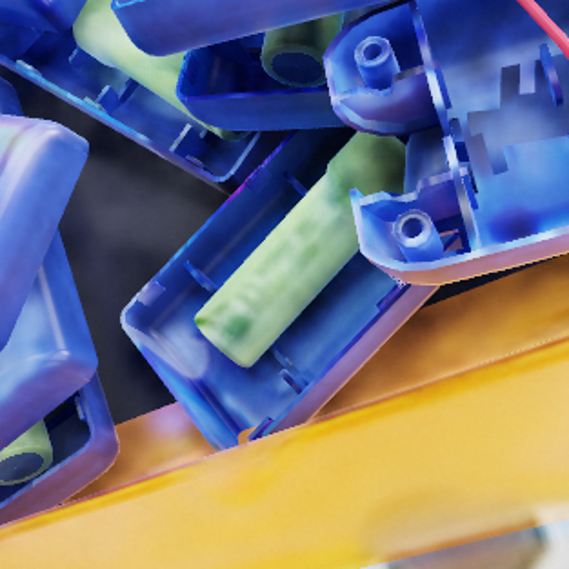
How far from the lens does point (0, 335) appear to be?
5.57 inches

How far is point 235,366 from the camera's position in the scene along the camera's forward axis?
15.5 centimetres

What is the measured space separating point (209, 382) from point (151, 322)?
0.018 meters

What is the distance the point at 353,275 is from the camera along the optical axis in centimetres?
15.1

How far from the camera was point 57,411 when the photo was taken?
16.7 centimetres

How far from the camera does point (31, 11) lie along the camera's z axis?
0.176 meters

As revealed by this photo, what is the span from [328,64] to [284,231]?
3.4cm

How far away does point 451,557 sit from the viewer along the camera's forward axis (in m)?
0.106

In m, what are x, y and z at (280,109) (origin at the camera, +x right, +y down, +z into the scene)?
(-0.001, -0.031, 0.147)

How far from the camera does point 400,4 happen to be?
11.9 cm

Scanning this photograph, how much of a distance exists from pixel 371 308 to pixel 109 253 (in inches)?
2.68

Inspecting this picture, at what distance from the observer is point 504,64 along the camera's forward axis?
123 mm

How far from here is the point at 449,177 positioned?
10.8 centimetres

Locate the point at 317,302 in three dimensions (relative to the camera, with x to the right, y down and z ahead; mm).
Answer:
(6, 3, 152)

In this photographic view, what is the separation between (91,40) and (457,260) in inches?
4.42

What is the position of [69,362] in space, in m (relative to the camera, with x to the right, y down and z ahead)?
(-0.037, 0.014, 0.142)
